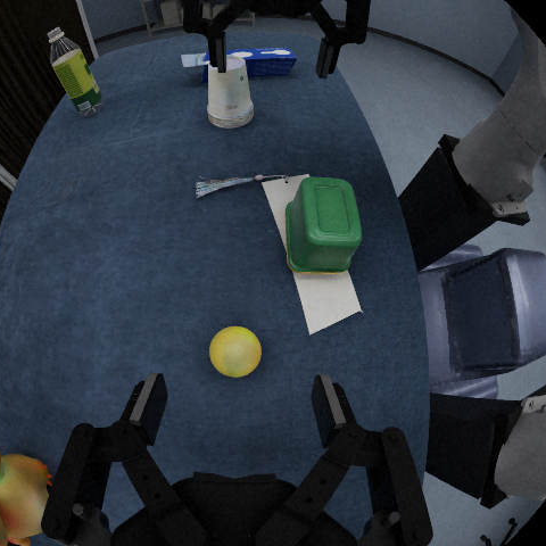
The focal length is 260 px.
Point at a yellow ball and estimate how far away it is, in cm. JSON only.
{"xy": [233, 341], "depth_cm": 22.2}
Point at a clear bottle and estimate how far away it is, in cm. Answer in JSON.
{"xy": [67, 61], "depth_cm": 27.1}
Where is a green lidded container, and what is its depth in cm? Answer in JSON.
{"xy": [328, 221], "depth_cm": 22.7}
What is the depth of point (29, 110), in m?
0.519
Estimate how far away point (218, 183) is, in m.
0.327
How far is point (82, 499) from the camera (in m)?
0.057
